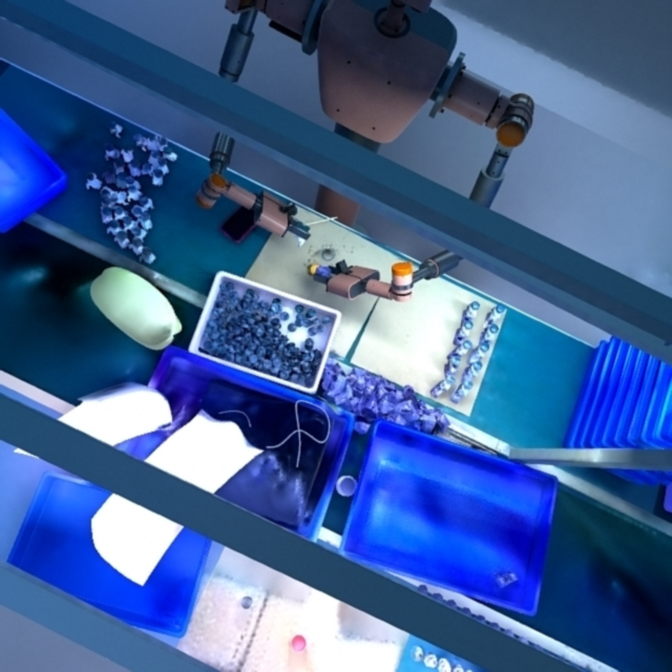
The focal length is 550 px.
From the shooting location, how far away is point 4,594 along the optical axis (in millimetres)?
863

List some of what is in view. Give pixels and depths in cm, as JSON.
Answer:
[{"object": "light green bag", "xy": [125, 306], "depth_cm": 154.5}, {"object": "empty blue tray", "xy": [482, 501], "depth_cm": 166.2}, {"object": "pale pink tray", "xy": [269, 293], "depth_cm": 168.5}]

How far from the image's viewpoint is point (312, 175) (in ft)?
3.874

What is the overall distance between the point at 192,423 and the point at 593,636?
4.382 ft

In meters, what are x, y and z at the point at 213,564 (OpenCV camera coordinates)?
(-0.337, 0.630, 1.511)

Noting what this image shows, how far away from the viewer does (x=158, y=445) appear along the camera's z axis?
156.6 centimetres

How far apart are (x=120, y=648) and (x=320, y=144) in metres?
0.823

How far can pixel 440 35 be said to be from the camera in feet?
4.361

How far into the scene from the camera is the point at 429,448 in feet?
5.518

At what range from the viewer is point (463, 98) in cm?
138.0

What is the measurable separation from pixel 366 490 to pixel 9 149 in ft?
5.050

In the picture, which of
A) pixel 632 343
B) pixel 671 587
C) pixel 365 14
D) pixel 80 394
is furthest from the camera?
pixel 671 587

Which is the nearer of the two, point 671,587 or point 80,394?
point 80,394

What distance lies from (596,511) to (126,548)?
1394 millimetres

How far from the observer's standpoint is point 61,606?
2.854 ft

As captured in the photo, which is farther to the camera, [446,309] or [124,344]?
[446,309]

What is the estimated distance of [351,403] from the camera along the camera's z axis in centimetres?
163.7

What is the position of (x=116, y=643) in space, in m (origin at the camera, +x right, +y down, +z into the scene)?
(-0.348, 0.486, 0.868)
